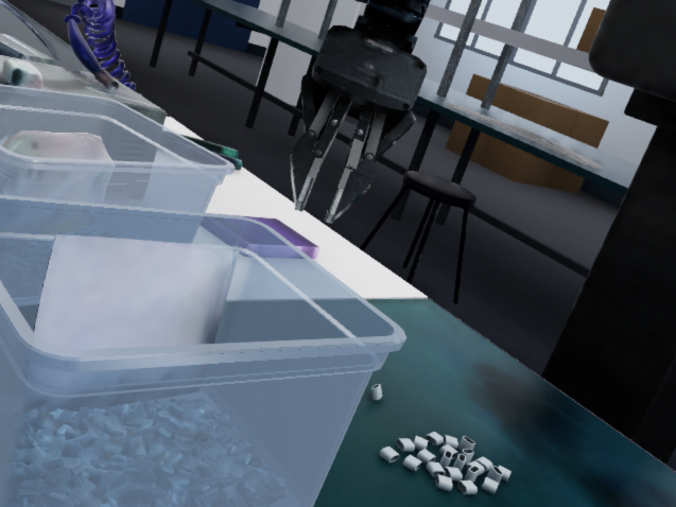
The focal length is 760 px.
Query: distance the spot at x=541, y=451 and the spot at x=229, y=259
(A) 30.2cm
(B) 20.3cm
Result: A
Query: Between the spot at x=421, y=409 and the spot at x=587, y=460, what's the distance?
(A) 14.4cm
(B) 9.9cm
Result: A
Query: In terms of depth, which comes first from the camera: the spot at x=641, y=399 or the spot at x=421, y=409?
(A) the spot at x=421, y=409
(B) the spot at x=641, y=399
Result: A
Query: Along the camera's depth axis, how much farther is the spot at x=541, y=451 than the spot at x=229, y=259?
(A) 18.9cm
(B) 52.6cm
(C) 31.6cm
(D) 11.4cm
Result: D
